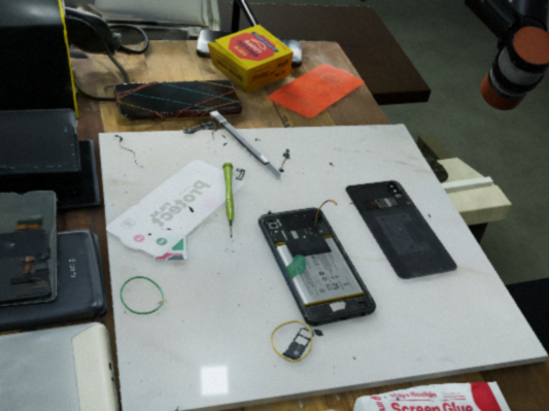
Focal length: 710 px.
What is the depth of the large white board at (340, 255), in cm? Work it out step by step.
Real span ~ 40.5 cm
Opposite edges: (110, 276), (478, 244)
Apparent span = sqrt((478 - 110)**2 + (276 - 244)**2) = 369 px
Distance = focal length * real span / apparent span = 710 * 40.5 / 369 = 77.9 cm
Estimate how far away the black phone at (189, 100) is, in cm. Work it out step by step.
Real span ~ 16.2 cm
Opposite edges: (116, 102), (238, 99)
Apparent span = sqrt((238 - 116)**2 + (102 - 99)**2) = 122 px
Distance = focal length * real span / apparent span = 710 * 16.2 / 122 = 94.3 cm
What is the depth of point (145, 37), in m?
1.09
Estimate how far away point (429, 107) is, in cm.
254.0
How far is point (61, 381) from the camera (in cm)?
60.3
